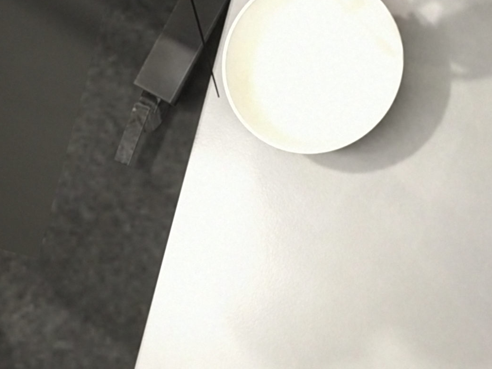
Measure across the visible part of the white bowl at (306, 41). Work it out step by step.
Actual span: about 17.7 cm
Edge pixels: (227, 96), (399, 31)
Span in pixels = sqrt((399 - 227)^2 + (96 - 31)^2) = 184 px
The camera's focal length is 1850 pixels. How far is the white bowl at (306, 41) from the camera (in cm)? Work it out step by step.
Depth = focal length * actual span / span in pixels = 1850 * 17.7 / 184 = 178.0 cm
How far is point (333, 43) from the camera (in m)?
1.833
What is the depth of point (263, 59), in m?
1.831
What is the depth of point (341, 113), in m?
1.813
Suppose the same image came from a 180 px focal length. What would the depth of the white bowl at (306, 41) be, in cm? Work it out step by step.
Depth = focal length * actual span / span in pixels = 180 * 17.7 / 184 = 17.3 cm
